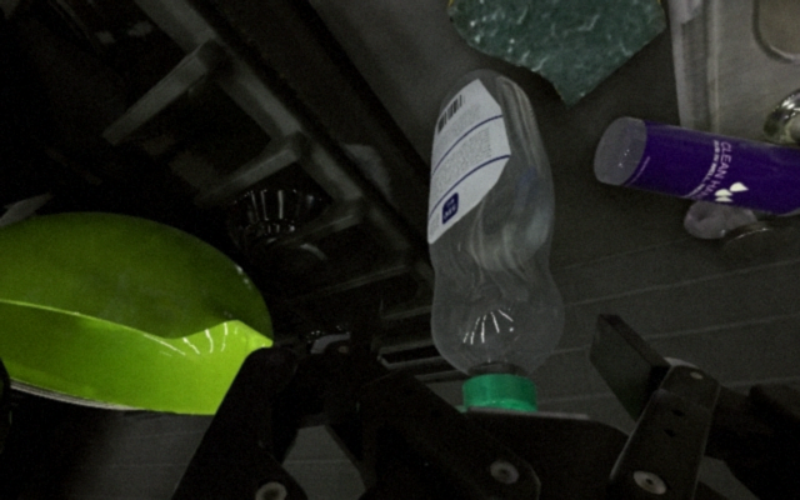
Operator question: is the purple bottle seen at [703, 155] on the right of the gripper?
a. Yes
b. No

a

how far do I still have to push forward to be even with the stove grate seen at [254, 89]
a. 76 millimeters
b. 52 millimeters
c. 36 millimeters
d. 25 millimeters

b

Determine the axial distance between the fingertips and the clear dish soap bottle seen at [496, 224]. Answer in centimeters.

2.3 centimeters

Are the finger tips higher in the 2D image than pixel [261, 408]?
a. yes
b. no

a

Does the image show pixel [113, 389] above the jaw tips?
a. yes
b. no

b

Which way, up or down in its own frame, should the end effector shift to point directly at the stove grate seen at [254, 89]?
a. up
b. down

a

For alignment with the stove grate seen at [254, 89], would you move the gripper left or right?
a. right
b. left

b

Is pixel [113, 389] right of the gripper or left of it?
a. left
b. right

a

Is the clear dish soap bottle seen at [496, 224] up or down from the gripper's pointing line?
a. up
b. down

a

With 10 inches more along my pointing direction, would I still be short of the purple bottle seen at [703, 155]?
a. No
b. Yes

a

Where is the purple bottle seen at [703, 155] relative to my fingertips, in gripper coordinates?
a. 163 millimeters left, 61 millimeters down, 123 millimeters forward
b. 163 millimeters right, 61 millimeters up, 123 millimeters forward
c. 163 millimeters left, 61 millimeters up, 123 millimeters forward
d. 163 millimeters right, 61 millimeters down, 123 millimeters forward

b

